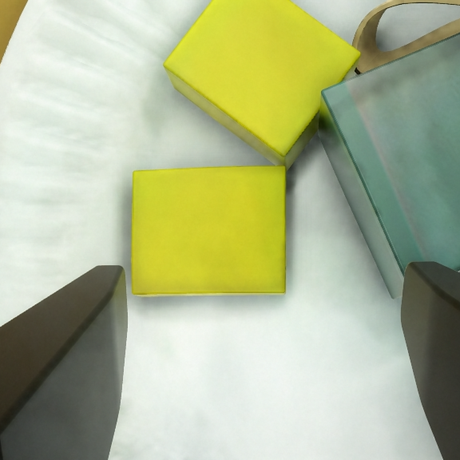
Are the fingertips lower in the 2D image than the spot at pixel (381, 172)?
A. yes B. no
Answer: A
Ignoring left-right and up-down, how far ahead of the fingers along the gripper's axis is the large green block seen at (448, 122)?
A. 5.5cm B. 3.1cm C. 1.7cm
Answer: B
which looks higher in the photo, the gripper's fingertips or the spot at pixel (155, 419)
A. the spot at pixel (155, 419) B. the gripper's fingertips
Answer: B
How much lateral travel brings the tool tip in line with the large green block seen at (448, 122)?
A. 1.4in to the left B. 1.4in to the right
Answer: B
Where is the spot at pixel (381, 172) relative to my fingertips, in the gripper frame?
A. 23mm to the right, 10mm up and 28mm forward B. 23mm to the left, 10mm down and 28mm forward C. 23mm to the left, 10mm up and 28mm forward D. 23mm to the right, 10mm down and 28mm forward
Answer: A
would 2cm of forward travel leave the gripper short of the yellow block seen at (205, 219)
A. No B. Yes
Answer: B
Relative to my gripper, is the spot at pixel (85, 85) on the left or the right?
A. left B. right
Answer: A
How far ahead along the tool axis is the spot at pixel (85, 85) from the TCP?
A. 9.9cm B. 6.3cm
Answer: B
